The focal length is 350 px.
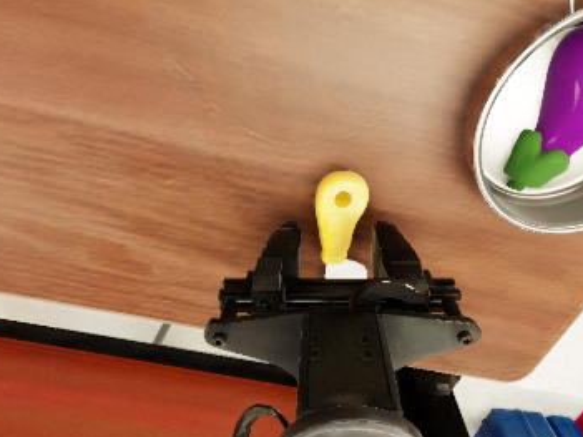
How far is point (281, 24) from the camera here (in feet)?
0.482

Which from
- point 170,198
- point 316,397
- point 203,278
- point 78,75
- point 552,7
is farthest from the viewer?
point 203,278

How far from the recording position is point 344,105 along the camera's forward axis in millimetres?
161

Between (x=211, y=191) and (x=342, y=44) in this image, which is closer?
(x=342, y=44)

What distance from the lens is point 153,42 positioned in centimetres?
15.5

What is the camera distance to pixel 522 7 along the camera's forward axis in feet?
0.443

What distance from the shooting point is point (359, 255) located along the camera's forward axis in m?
0.202

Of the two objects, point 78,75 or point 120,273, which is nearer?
point 78,75

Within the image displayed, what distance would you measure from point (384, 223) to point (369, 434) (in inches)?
4.23

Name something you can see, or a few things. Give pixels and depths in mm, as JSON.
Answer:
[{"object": "knife", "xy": [336, 218], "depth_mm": 169}]

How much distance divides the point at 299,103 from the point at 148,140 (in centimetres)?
7.8

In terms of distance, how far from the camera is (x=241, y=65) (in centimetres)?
15.7

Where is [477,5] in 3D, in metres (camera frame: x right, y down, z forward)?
(0.079, -0.090, 0.136)

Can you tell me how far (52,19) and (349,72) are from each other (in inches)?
5.09

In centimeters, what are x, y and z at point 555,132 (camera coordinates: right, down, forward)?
(11.9, -3.9, 14.4)

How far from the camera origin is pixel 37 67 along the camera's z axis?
0.165 metres

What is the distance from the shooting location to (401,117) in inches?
6.35

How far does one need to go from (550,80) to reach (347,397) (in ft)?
0.508
